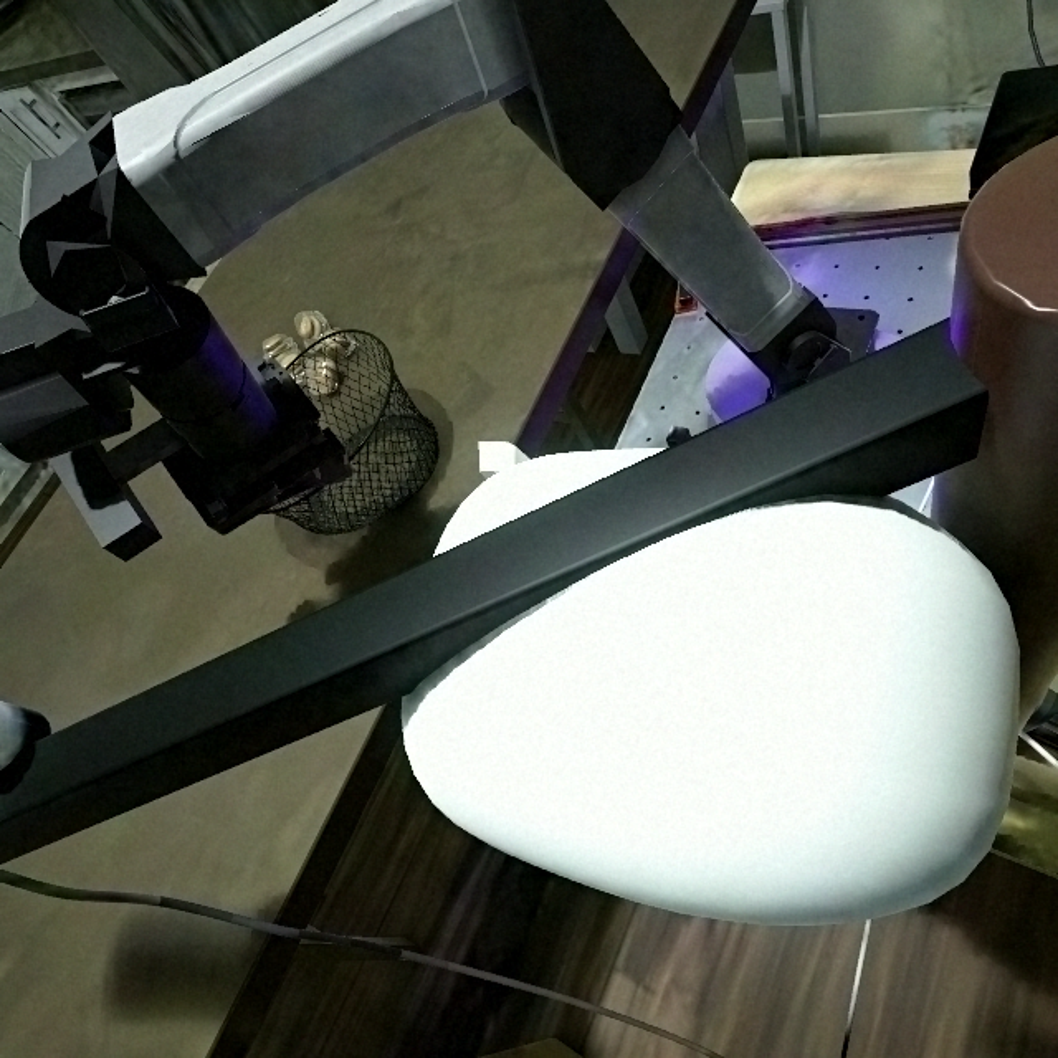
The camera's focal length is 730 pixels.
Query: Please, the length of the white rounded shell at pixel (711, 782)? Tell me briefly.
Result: Somewhere around 4 inches.
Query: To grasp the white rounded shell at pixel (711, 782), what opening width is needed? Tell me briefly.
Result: Looks like 2 inches.
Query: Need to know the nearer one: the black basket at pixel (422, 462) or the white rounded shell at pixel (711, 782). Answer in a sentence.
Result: The white rounded shell is nearer the lens.
